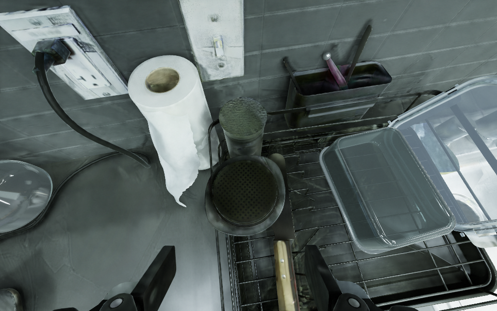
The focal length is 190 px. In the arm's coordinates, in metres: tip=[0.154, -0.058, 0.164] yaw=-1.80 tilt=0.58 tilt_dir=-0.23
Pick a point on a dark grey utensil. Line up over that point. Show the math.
Dark grey utensil: at (364, 38)
Spot straight below the gripper: (245, 242)
Error right in the picture ≈ 0.172 m
Error up in the picture ≈ 0.265 m
Picture right, in the arm's axes = (cos(yaw), sin(yaw)) = (cos(-1.80), sin(-1.80)) = (-0.227, -0.974)
Picture up, in the arm's axes = (-sin(yaw), cos(yaw)) = (0.974, -0.227)
Move = error right · picture right + error up · picture up = 0.172 · (-0.227, -0.974) + 0.265 · (0.974, -0.227) = (0.219, -0.228) m
New position = tip + move = (0.154, -0.058) + (0.219, -0.228) = (0.373, -0.286) m
Distance to move = √(0.219² + (-0.228)²) = 0.316 m
Lined up before the move (within 0.02 m)? 0.316 ≥ 0.02, so no
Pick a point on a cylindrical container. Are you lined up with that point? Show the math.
Cylindrical container: at (246, 128)
Spot straight below the gripper: (245, 242)
Error right in the picture ≈ 0.004 m
Error up in the picture ≈ 0.121 m
Picture right, in the arm's axes = (cos(yaw), sin(yaw)) = (cos(-1.80), sin(-1.80)) = (-0.227, -0.974)
Picture up, in the arm's axes = (-sin(yaw), cos(yaw)) = (0.974, -0.227)
Move = error right · picture right + error up · picture up = 0.004 · (-0.227, -0.974) + 0.121 · (0.974, -0.227) = (0.117, -0.031) m
New position = tip + move = (0.154, -0.058) + (0.117, -0.031) = (0.271, -0.089) m
Distance to move = √(0.117² + (-0.031)²) = 0.121 m
Lined up (within 0.02 m)? 0.121 ≥ 0.02, so no
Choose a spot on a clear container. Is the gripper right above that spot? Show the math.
Clear container: at (362, 191)
Spot straight below the gripper: (245, 242)
Error right in the picture ≈ 0.165 m
Error up in the picture ≈ 0.065 m
Picture right, in the arm's axes = (cos(yaw), sin(yaw)) = (cos(-1.80), sin(-1.80)) = (-0.227, -0.974)
Picture up, in the arm's axes = (-sin(yaw), cos(yaw)) = (0.974, -0.227)
Move = error right · picture right + error up · picture up = 0.165 · (-0.227, -0.974) + 0.065 · (0.974, -0.227) = (0.026, -0.175) m
New position = tip + move = (0.154, -0.058) + (0.026, -0.175) = (0.180, -0.233) m
Distance to move = √(0.026² + (-0.175)²) = 0.177 m
Lined up (within 0.02 m)? 0.177 ≥ 0.02, so no
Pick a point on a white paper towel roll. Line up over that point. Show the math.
White paper towel roll: at (178, 87)
Spot straight below the gripper: (245, 242)
Error right in the picture ≈ -0.074 m
Error up in the picture ≈ 0.162 m
Picture right, in the arm's axes = (cos(yaw), sin(yaw)) = (cos(-1.80), sin(-1.80)) = (-0.227, -0.974)
Picture up, in the arm's axes = (-sin(yaw), cos(yaw)) = (0.974, -0.227)
Move = error right · picture right + error up · picture up = -0.074 · (-0.227, -0.974) + 0.162 · (0.974, -0.227) = (0.175, 0.035) m
New position = tip + move = (0.154, -0.058) + (0.175, 0.035) = (0.329, -0.023) m
Distance to move = √(0.175² + 0.035²) = 0.178 m
Lined up before the move (within 0.02 m)? 0.178 ≥ 0.02, so no
